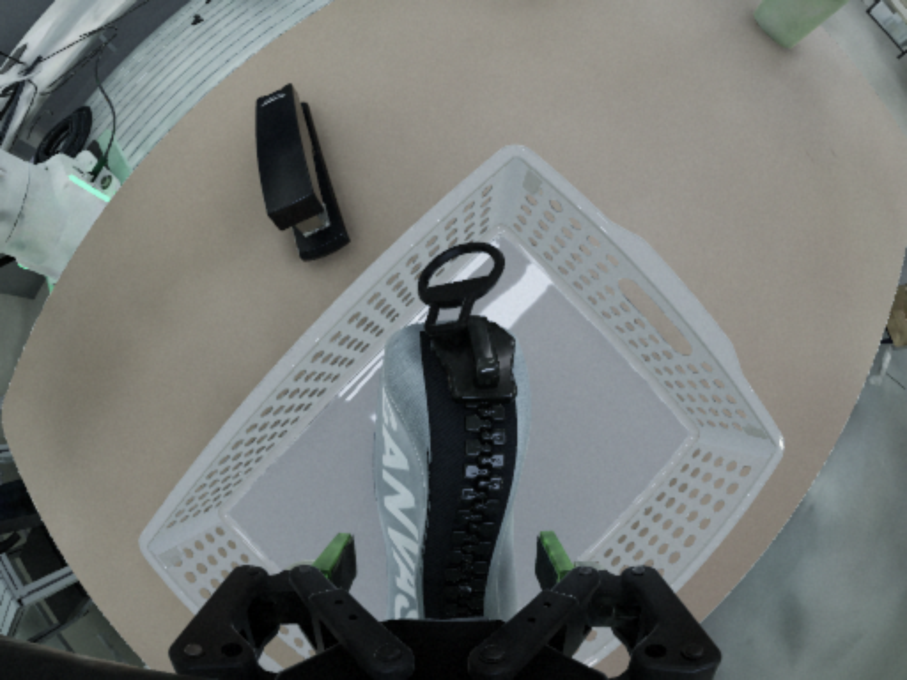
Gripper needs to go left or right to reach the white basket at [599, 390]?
Right.
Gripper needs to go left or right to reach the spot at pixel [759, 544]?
Right.
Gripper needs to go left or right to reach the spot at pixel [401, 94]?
Left.
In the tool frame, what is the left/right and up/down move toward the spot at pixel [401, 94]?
0.034 meters to the left, then 0.278 meters up.
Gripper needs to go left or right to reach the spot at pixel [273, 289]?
Left.
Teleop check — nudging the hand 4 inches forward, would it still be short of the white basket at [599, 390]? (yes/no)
No.
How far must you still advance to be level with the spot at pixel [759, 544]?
0.050 meters.
